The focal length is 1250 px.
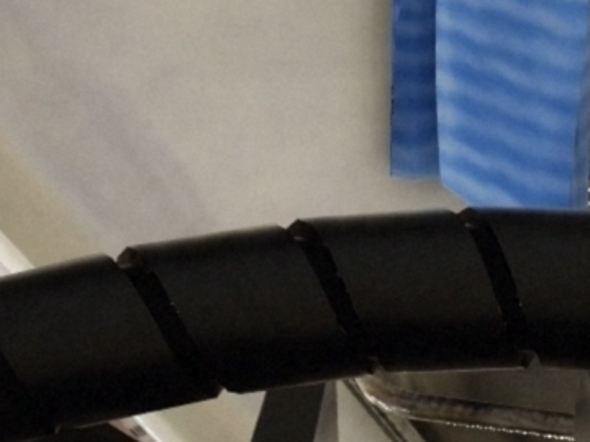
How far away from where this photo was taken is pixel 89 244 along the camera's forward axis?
0.324m

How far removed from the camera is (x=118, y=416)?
85 millimetres

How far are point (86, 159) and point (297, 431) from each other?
190 millimetres

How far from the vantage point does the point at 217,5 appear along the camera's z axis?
310 millimetres

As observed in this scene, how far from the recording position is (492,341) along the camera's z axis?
8.3 centimetres

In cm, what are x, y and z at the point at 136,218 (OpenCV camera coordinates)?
(-4.0, 0.0, 32.6)

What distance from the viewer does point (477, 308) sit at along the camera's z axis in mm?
82

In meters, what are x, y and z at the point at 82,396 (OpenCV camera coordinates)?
(-0.013, 0.011, 0.082)

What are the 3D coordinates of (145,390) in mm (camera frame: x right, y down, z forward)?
(-10, 11, 83)

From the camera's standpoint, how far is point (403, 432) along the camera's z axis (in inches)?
13.72

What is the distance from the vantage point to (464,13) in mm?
280

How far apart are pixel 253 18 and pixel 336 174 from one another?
45mm

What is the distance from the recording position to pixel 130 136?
32.3 centimetres

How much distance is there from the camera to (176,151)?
1.067 feet
